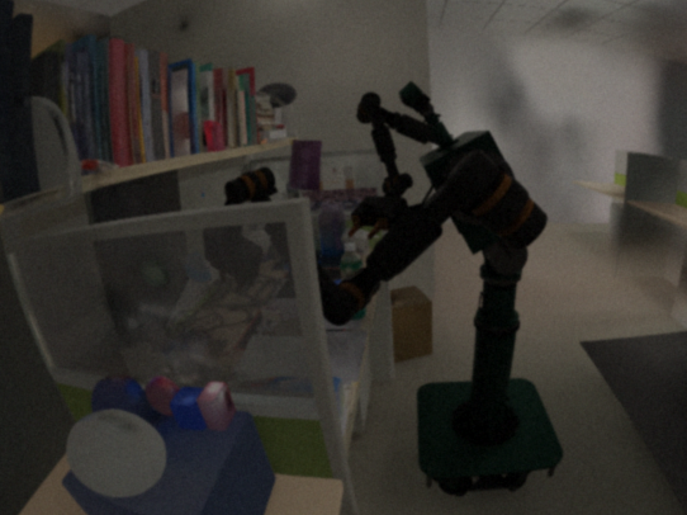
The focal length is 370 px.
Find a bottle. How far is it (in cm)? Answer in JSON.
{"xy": [332, 237], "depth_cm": 151.3}
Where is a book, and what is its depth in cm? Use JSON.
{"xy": [102, 128], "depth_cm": 47.7}
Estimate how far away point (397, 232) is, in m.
0.637
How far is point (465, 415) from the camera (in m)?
1.260
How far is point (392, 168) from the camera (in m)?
1.168
